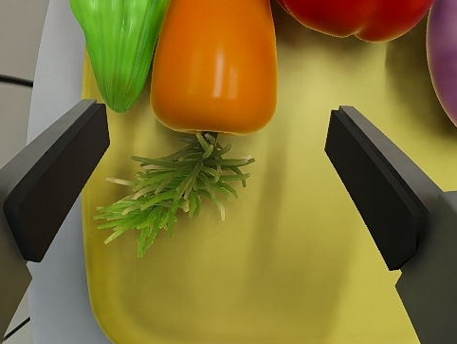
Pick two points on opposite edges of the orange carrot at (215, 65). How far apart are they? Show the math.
True span ~ 4.5 cm
Edge pixels: (156, 46), (277, 85)
Apparent span = sqrt((277 - 156)**2 + (85 - 46)**2) = 127 px
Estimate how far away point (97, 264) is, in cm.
13.6
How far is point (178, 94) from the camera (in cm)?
10.0
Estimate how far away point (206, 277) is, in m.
0.144
